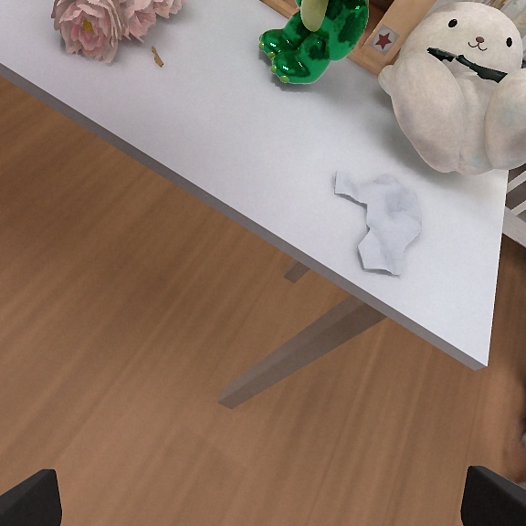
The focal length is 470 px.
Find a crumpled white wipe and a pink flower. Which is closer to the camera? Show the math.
Crumpled white wipe: at (402, 207), depth ~ 58.9 cm
Pink flower: at (102, 36), depth ~ 52.1 cm
Comparison: 52.1 < 58.9
Closer: pink flower
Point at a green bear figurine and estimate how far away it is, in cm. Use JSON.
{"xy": [291, 49], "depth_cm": 61.8}
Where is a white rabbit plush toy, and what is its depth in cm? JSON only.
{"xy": [476, 111], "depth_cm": 57.2}
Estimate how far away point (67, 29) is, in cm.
50.7
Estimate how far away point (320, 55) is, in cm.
58.9
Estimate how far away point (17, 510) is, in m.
0.09
